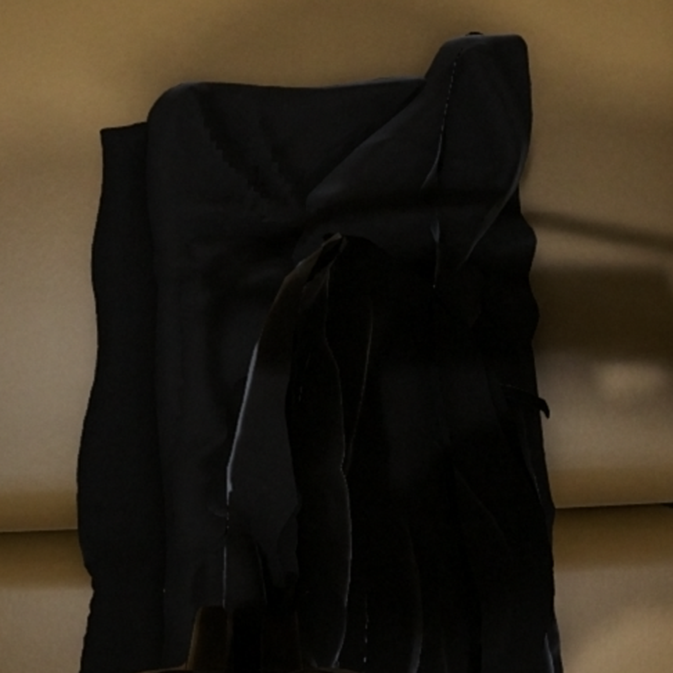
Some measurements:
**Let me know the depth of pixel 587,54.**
about 14.9 inches

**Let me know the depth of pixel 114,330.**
about 12.9 inches

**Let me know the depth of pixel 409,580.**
about 9.6 inches

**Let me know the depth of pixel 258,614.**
about 5.7 inches

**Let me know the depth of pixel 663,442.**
about 14.6 inches

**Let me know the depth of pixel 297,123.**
about 13.4 inches

